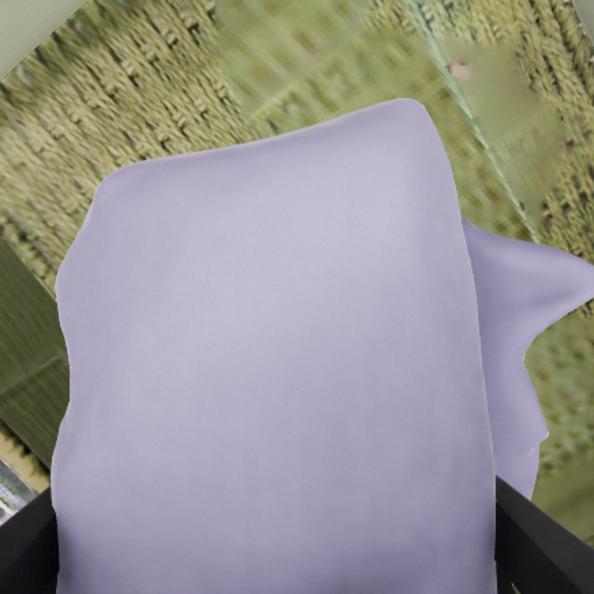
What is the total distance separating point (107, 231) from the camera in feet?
0.248

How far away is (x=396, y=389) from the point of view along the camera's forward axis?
7.0 cm

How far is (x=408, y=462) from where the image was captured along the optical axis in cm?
7.1

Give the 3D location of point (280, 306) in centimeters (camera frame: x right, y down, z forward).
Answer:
(-0.2, 0.1, 6.7)

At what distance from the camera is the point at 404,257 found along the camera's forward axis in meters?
0.070

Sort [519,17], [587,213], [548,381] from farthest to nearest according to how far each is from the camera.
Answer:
[548,381] → [587,213] → [519,17]

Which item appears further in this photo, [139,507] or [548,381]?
[548,381]

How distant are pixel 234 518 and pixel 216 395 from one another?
0.052 ft

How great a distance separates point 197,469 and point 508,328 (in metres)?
0.064

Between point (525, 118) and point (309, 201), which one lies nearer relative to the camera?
point (309, 201)

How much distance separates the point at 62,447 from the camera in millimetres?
79

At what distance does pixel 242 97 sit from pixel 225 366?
20.0cm

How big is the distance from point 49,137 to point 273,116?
99 millimetres

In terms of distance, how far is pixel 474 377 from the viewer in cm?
7.9

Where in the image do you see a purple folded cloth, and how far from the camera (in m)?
[195,456], 0.067 m

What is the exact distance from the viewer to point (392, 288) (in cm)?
6.9

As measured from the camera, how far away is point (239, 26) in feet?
0.767

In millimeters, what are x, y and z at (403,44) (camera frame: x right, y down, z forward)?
(45, -107, 240)
